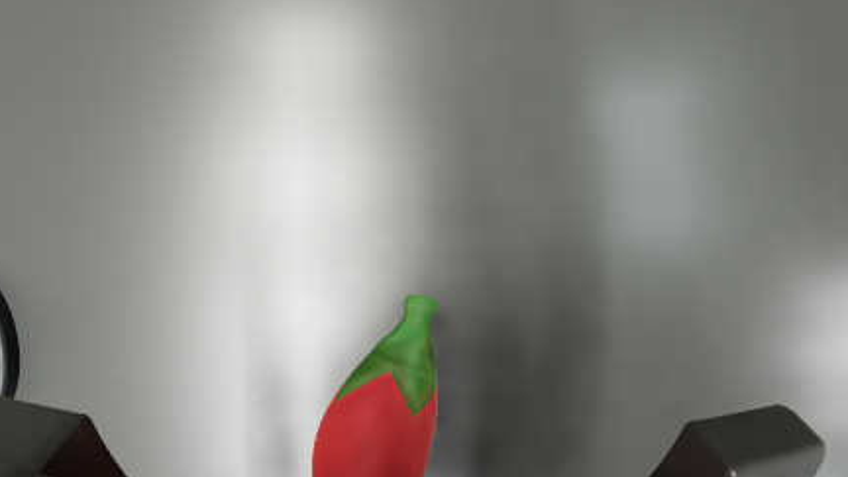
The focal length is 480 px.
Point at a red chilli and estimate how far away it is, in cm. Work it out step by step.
Location: (393, 403)
Edges: (331, 400), (435, 419)
Span in pixels = √((435 − 331)² + (419 − 400)²) = 106 px
Physical span ≈ 3.1 cm
Depth = focal length × physical span / span in pixels = 480 × 3.1 / 106 = 14.0 cm
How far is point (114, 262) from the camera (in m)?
0.155
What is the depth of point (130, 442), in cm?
15.1
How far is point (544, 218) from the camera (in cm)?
16.0
